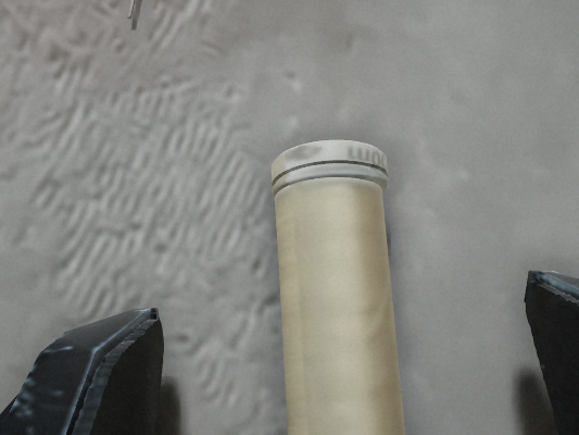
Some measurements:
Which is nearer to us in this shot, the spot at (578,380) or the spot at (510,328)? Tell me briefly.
The spot at (578,380), by the look of it.
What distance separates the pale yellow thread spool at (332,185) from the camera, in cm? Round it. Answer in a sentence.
I'd estimate 10 cm.
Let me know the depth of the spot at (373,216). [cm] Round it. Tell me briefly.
Roughly 11 cm.
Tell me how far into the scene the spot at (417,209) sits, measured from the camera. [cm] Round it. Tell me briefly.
Estimated at 12 cm.
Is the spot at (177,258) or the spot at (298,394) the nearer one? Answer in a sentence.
The nearer one is the spot at (298,394).
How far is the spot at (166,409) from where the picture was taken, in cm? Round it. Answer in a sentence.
It's about 11 cm away.
